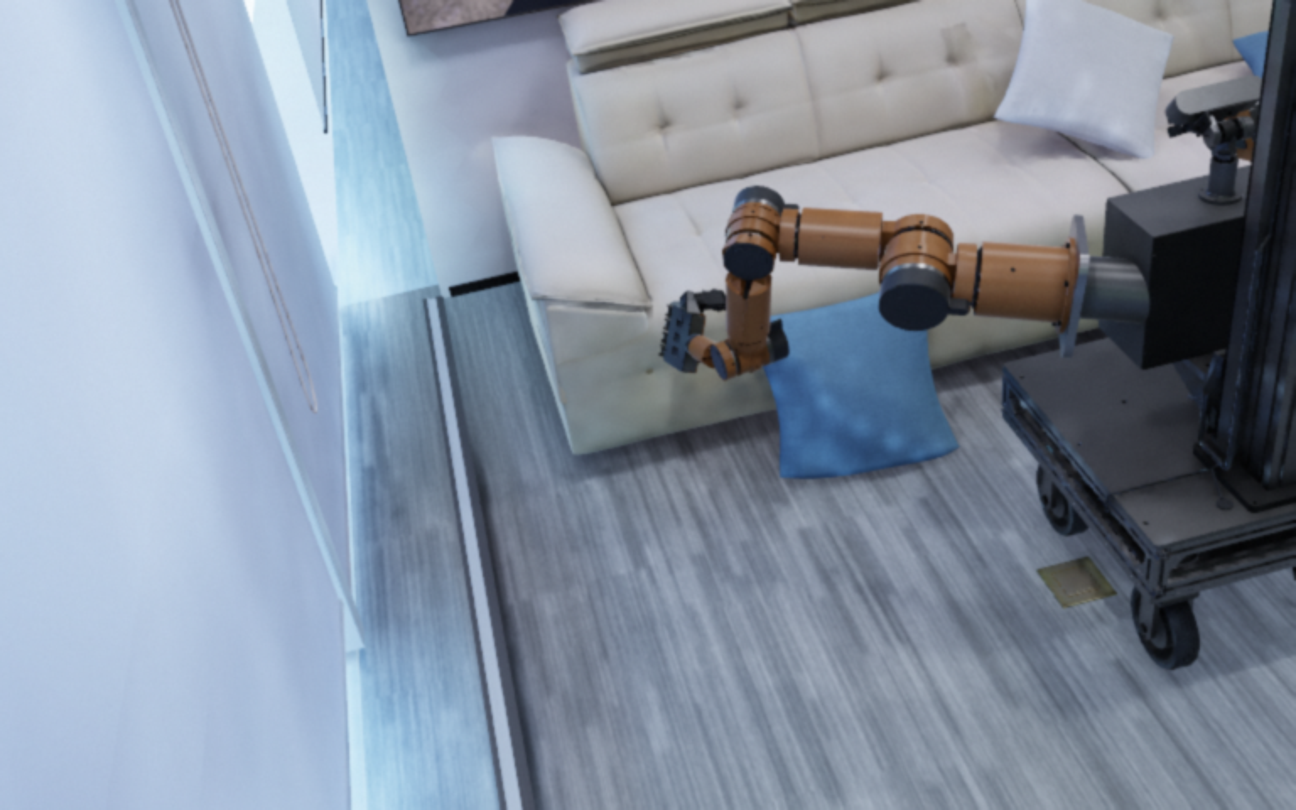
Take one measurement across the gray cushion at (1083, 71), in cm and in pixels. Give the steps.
True size ~ 38.0 cm
Edges: (1018, 54), (1159, 92)
Size in the image = sqrt((1159 - 1018)**2 + (92 - 54)**2) = 146 px
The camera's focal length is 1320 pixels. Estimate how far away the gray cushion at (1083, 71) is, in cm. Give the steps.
Distance = focal length * true size / size in the image = 1320 * 38.0 / 146 = 343.6 cm
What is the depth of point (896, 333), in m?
3.046
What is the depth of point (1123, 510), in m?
2.292
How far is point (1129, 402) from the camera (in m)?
2.524
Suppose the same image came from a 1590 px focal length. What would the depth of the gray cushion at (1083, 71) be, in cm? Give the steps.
Distance = focal length * true size / size in the image = 1590 * 38.0 / 146 = 413.8 cm
